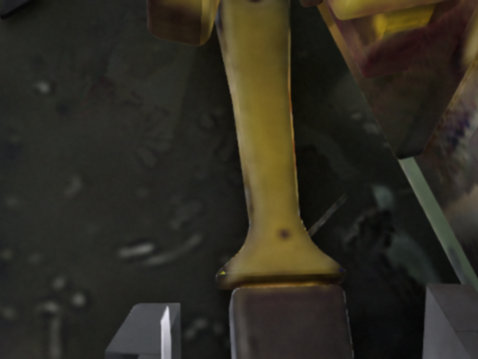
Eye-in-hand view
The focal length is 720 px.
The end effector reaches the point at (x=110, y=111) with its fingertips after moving 4.7 centimetres to the left, 2.9 centimetres up and 7.6 centimetres forward.
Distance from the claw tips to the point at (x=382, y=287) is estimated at 5.7 centimetres.
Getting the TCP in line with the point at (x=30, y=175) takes 6.3 centimetres to the left and 1.6 centimetres up.
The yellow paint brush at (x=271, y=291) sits 3.8 centimetres from the gripper's fingertips.
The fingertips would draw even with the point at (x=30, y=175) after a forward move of 6.1 centimetres.
